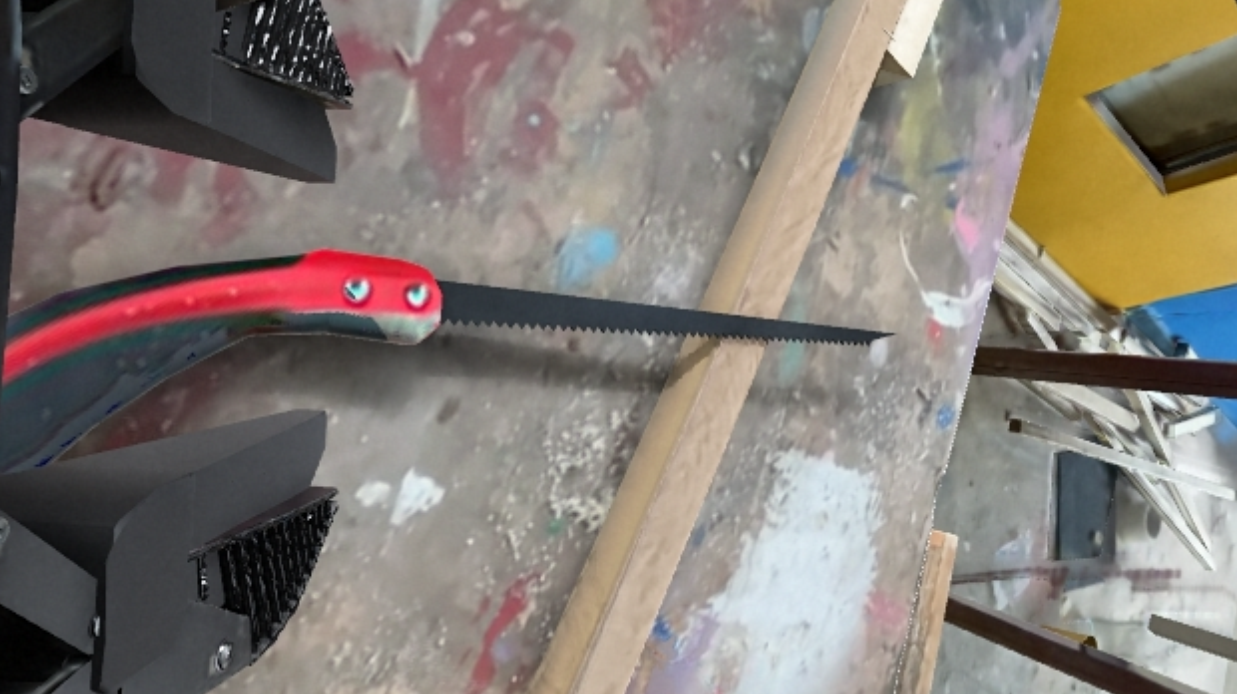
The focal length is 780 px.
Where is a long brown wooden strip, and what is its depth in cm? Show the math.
Pixel: (621, 559)
Edges: (566, 603), (646, 639)
Span in the image = √((646 - 566)² + (639 - 603)²) = 88 px
True span ≈ 3.5 cm
Depth = focal length · true span / span in the image = 780 · 3.5 / 88 = 31.0 cm
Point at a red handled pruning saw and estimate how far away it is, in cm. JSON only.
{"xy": [136, 324], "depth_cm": 22.2}
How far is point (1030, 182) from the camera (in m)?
1.27
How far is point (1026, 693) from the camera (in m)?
1.49
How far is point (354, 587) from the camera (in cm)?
27.6
